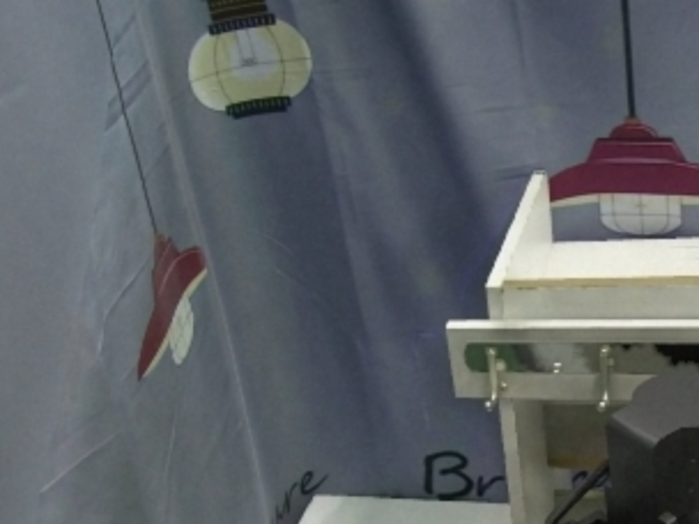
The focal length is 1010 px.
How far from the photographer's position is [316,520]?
1185 millimetres

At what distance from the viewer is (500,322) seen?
74.0cm

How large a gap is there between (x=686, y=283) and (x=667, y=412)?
6.63 inches

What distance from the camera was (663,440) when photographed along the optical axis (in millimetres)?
537

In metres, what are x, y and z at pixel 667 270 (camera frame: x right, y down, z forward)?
(0.281, 0.007, 0.896)

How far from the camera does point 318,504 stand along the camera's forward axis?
47.76 inches

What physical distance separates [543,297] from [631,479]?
0.198m

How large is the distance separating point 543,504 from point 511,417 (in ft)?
0.561

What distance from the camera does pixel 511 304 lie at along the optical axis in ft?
2.440

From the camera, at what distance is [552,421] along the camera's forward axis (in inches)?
36.03

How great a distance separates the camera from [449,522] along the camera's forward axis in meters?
1.141

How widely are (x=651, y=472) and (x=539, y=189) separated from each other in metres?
0.415

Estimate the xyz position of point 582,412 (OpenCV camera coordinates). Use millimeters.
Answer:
(208, 134, 901)

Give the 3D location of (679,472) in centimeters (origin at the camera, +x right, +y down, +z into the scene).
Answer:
(18.0, 11.5, 55.1)

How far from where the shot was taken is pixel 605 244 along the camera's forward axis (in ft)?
3.179

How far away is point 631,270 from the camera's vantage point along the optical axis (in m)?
0.909
